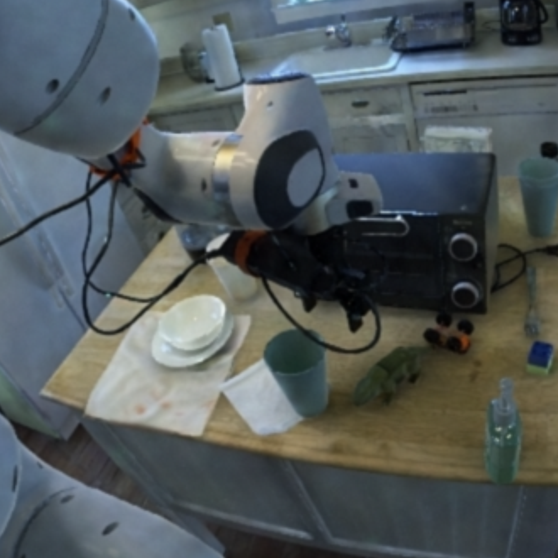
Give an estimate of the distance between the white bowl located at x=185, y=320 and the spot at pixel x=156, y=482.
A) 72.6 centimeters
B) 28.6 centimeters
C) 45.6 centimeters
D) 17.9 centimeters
C
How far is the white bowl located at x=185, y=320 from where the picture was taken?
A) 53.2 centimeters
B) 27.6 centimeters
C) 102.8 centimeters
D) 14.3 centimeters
C
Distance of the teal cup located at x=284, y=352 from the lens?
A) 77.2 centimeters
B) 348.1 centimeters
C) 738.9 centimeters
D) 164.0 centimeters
A
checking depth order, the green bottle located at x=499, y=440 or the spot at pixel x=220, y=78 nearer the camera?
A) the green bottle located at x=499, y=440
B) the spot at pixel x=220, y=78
A
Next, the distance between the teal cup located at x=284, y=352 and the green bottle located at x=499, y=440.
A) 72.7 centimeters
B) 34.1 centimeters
B
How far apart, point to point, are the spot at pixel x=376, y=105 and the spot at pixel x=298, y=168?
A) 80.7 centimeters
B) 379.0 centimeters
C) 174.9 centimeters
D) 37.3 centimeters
C
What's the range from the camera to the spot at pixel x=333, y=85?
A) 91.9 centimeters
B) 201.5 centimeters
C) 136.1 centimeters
B
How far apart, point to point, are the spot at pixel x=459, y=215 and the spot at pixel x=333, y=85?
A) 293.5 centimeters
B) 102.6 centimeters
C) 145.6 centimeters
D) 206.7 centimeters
C
